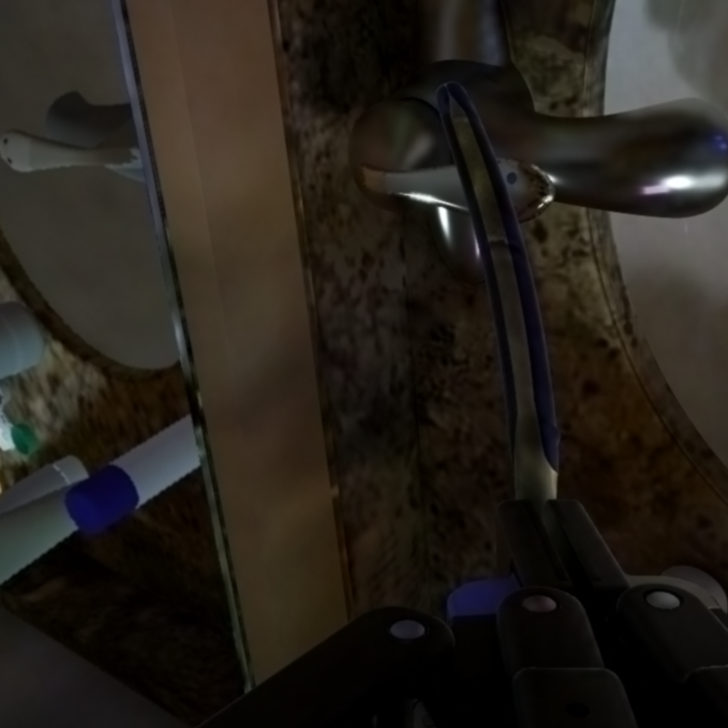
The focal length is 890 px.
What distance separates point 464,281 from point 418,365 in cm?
7.0

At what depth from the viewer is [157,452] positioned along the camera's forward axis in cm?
39.3

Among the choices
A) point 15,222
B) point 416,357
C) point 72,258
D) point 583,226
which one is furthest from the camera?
point 416,357

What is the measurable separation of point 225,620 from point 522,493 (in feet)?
1.025

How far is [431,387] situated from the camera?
511 mm

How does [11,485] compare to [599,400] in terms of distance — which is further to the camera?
[599,400]

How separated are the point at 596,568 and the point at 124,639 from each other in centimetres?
31.2

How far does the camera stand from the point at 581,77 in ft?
1.268

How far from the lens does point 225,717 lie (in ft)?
0.325

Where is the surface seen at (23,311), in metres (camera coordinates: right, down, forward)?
(-0.125, -0.019, 0.329)

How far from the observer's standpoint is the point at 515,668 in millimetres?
107

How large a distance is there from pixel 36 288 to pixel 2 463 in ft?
0.218

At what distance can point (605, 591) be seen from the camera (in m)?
0.130

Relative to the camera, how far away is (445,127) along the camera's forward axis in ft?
0.752

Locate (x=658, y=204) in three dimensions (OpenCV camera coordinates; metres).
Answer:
(0.103, -0.056, 0.310)

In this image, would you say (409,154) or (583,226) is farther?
(583,226)

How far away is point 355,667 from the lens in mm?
108
